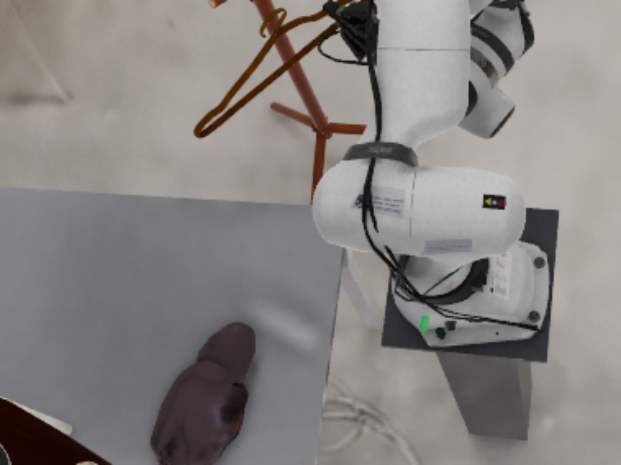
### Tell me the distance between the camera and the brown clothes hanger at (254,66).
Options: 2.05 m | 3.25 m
2.05 m

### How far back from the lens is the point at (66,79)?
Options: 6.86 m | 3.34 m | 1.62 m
3.34 m

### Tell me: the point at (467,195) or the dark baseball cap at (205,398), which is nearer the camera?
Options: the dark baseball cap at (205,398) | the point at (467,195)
the point at (467,195)

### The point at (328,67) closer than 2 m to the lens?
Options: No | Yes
No

